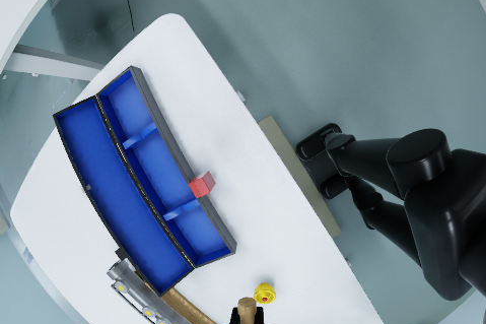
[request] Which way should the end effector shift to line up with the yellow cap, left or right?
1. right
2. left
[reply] 1
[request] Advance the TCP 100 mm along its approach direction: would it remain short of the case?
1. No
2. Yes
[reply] 1
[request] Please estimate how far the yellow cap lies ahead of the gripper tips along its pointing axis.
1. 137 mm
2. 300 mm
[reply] 1
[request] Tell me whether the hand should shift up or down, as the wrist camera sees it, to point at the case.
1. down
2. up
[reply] 2
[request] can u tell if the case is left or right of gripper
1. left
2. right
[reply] 1
